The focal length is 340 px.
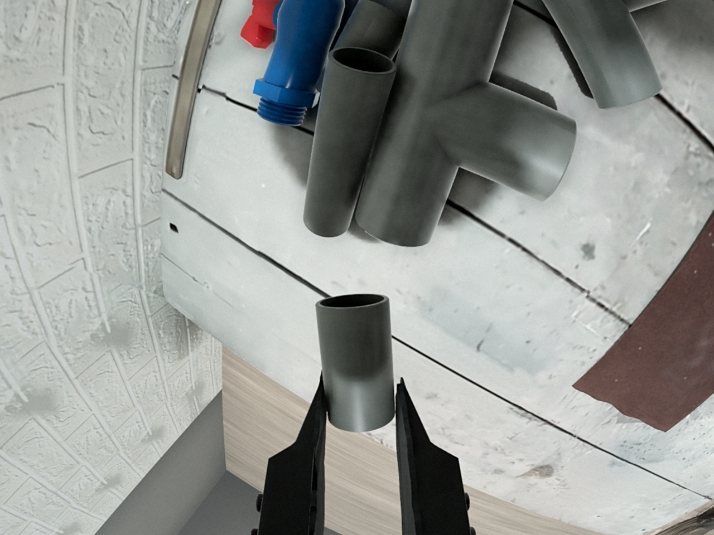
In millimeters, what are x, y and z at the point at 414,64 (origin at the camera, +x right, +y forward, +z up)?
(18, 91, 62)

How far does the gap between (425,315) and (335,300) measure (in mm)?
78

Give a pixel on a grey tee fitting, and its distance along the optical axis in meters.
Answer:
(394, 201), 0.114 meters

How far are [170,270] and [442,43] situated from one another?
245 millimetres

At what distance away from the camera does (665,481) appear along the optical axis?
0.16 m

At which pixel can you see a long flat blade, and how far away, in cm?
(199, 25), 13.6 cm

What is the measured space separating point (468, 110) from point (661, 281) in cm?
11.9

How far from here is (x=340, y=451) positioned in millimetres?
790

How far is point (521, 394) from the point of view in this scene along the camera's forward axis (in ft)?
0.56

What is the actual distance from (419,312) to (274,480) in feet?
0.39

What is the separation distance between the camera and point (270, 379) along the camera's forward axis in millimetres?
740

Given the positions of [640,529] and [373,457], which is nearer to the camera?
[640,529]

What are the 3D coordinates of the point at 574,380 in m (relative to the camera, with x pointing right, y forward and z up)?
(0.118, 0.153, -0.061)

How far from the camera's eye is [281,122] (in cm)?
12.6

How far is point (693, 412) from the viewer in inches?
5.00

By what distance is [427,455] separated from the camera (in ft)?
0.24

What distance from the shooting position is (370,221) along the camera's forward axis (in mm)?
123

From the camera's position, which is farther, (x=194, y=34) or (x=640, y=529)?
(x=640, y=529)

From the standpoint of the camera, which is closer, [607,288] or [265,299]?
[607,288]
